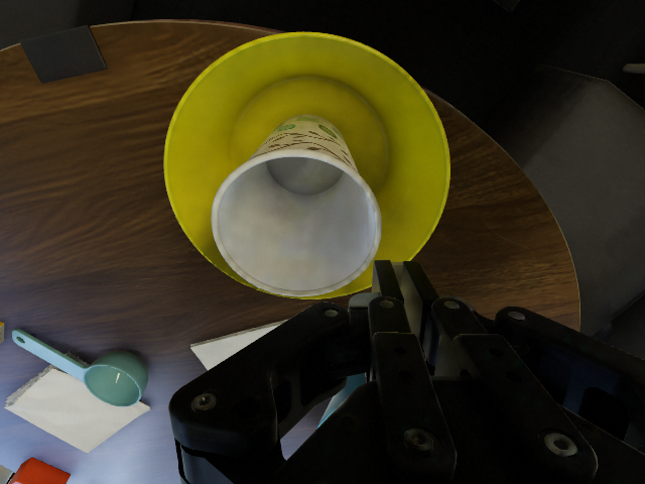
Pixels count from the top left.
1. Is the spot at <618, 266> located more distant from the camera compared to the teal measuring cup located at <124, 388>? Yes or no?
Yes
2. Depth of the spot at <509, 192> from the viewer? Use a full sentence.
The image puts the spot at <509, 192> at a depth of 31 centimeters.
3. Compute the depth of the spot at <406, 139> in camera coordinates. Use a full sentence.
The distance between the lens and the spot at <406, 139> is 25 centimeters.
4. For the log: distance between the spot at <509, 192> and the spot at <516, 34>? Use a full sentence.
The distance of the spot at <509, 192> from the spot at <516, 34> is about 114 centimeters.
